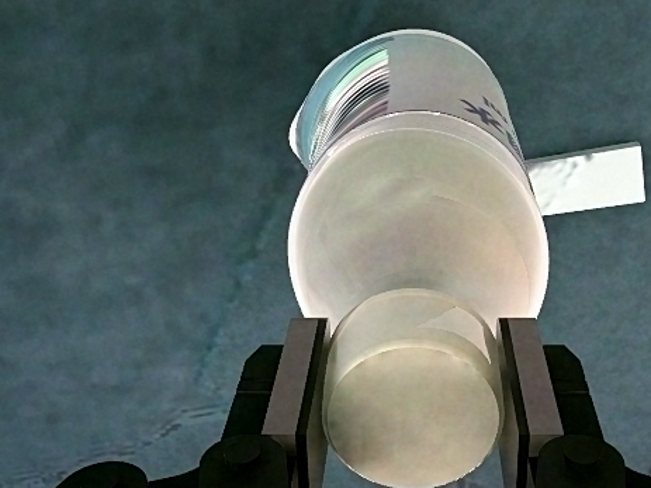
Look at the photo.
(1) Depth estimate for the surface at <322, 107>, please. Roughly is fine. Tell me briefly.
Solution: Close to 26cm.
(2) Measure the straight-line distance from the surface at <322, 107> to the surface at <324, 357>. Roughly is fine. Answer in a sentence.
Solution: They're about 10cm apart.
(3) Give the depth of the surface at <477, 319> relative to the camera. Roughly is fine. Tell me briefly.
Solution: Estimated at 17cm.
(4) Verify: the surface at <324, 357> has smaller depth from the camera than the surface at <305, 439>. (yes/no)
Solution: No.
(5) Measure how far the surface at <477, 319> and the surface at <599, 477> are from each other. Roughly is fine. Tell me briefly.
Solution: Somewhere around 4cm.
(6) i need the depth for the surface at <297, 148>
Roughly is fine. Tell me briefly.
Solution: About 29cm from the camera.
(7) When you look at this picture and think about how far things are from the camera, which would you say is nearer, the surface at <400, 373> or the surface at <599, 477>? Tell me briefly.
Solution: Should be the surface at <599, 477>.
